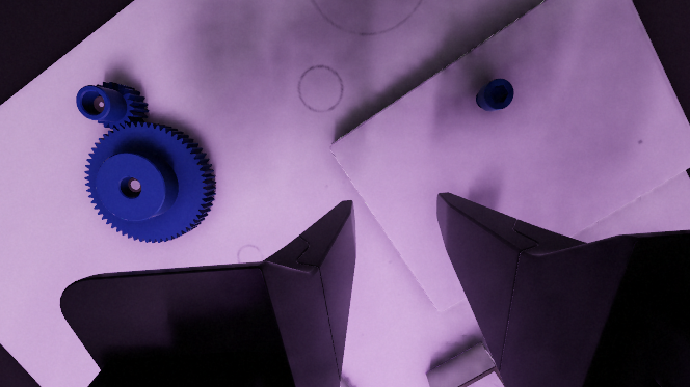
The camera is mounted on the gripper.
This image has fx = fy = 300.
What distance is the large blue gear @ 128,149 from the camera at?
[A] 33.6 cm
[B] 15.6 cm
[B]
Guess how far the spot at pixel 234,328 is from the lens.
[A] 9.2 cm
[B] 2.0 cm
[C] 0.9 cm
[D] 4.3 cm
[D]
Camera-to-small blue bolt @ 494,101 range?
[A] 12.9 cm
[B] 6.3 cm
[A]
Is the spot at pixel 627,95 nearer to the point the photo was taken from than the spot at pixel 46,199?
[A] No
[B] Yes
[B]
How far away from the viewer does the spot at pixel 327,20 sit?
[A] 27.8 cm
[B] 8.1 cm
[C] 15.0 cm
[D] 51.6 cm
[C]
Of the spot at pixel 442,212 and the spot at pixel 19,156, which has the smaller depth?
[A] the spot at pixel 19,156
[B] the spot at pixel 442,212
[B]
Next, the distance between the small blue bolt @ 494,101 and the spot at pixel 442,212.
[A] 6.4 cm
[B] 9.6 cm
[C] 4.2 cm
[A]
